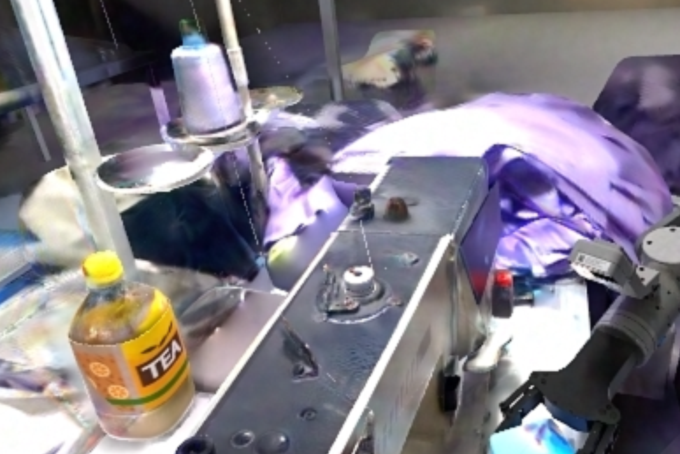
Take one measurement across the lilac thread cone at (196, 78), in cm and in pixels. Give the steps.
Real size ≈ 6.8 cm
Edge pixels: (175, 83), (233, 72)
Size in the image = √((233 - 175)² + (83 - 72)²) = 59 px
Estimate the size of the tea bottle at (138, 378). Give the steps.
Real size ≈ 16.9 cm
Edge pixels: (107, 286), (158, 438)
Size in the image = √((158 - 107)² + (438 - 286)²) = 160 px
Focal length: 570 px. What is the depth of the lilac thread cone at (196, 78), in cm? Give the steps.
Depth = focal length × real size / size in the image = 570 × 6.8 / 59 = 65.7 cm
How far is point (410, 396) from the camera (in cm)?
40.9
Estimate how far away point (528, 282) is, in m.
0.791
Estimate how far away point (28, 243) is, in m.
1.031
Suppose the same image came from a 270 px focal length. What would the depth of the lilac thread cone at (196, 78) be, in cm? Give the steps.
Depth = focal length × real size / size in the image = 270 × 6.8 / 59 = 31.1 cm
